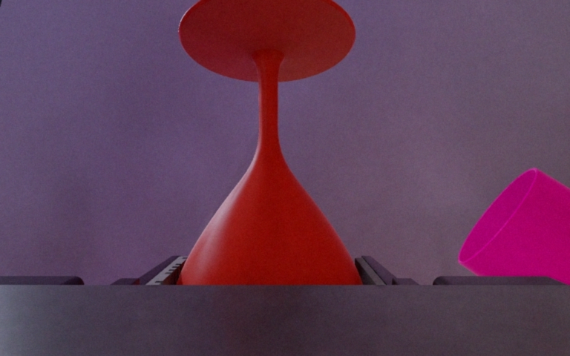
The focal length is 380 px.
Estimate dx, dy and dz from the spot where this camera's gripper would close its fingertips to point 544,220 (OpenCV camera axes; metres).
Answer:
(0.155, -0.013, 0.065)

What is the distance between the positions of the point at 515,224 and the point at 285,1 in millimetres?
185

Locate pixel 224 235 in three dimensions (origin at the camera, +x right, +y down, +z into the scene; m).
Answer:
(-0.020, 0.019, 0.129)

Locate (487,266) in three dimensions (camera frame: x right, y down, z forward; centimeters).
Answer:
(12.7, 5.6, 24.0)

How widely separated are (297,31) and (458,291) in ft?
0.393

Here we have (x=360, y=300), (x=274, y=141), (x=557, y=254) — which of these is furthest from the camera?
(x=557, y=254)

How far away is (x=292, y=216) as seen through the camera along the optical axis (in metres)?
0.132

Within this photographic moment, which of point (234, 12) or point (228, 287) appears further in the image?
point (234, 12)

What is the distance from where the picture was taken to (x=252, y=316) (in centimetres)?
5.3

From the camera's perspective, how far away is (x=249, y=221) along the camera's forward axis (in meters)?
0.129

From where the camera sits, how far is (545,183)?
0.233 metres

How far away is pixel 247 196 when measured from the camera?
5.43 inches

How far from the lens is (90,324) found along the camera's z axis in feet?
0.164

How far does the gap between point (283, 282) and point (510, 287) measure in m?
0.065

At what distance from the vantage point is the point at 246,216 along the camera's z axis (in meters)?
0.131

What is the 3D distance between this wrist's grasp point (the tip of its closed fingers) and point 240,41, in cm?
9.5

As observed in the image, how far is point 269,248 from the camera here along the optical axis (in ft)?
0.398

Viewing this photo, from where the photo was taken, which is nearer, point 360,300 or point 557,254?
point 360,300

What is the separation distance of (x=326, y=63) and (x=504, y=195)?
197 millimetres

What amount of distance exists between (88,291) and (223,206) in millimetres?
80

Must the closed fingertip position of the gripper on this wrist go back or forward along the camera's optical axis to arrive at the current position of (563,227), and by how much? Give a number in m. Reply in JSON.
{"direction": "forward", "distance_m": 0.063}

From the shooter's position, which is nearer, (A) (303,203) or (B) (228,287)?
(B) (228,287)

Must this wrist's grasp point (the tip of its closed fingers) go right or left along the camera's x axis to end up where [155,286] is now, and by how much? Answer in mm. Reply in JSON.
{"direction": "left", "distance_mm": 17}

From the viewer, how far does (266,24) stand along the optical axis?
14.7 cm

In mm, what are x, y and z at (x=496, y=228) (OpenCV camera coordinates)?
(164, 39, 298)

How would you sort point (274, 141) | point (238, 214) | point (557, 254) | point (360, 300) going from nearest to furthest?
point (360, 300), point (238, 214), point (274, 141), point (557, 254)
